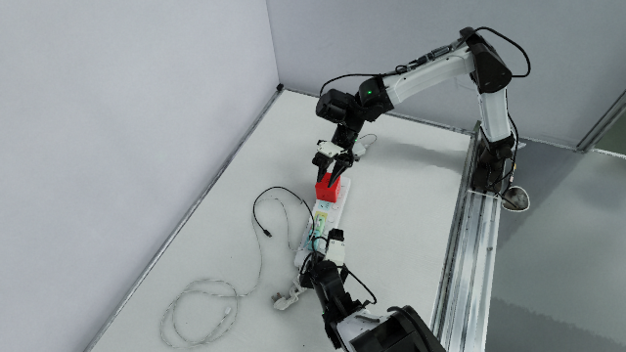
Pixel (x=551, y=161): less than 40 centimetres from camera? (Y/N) N
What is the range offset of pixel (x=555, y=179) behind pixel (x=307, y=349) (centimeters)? Something like 23.9 centimetres.
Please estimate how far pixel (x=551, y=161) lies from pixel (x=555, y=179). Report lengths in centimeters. approx 6.9 centimetres
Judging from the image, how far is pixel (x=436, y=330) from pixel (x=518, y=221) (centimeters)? It comes to 38.9 centimetres.
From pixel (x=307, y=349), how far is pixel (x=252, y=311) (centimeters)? Estimated: 15.9 centimetres.
